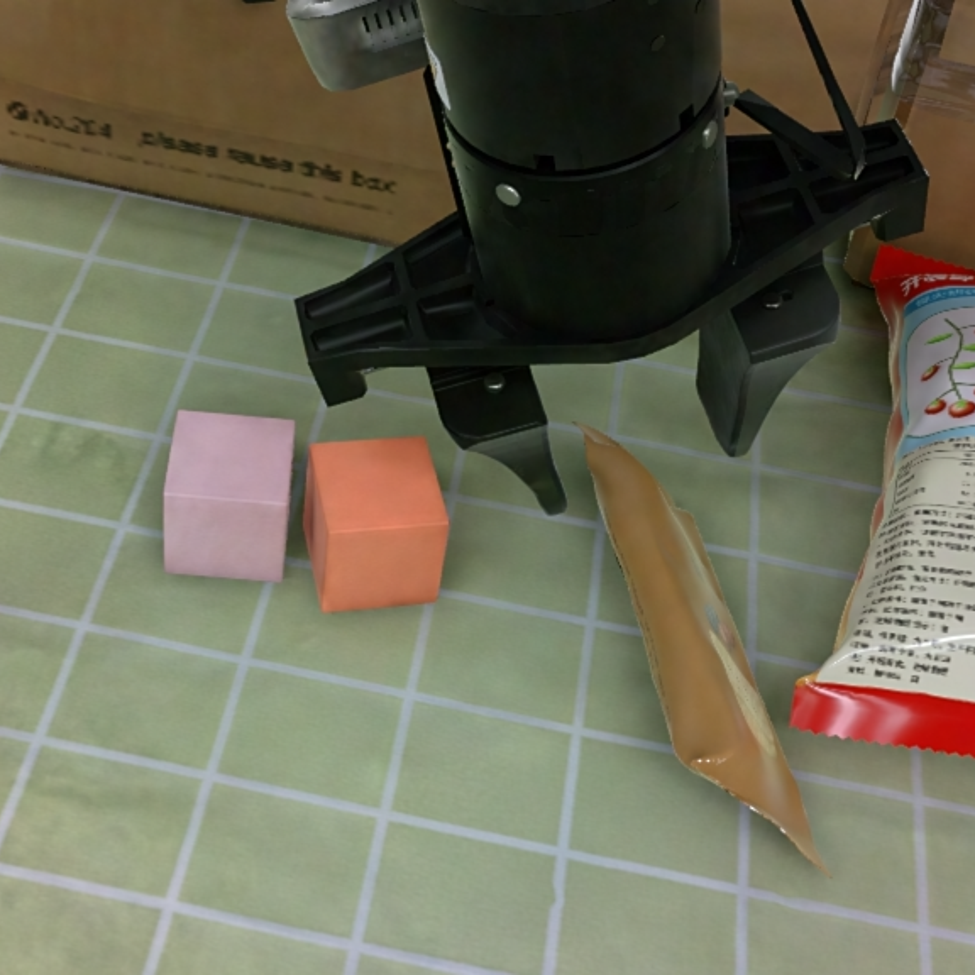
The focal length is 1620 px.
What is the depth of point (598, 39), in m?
0.29
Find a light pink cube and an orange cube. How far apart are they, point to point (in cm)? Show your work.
Light pink cube: at (214, 471), depth: about 46.2 cm
Orange cube: at (388, 501), depth: about 45.9 cm
Difference across the image: about 5.0 cm
Depth difference = 46.2 - 45.9 = 0.3 cm
Straight-line distance = sqrt(difference across the image^2 + depth difference^2) = sqrt(5.0^2 + 0.3^2) = 5.0 cm
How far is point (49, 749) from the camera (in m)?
0.44
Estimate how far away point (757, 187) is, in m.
0.37
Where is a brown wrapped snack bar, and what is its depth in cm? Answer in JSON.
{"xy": [669, 540], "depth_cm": 45.4}
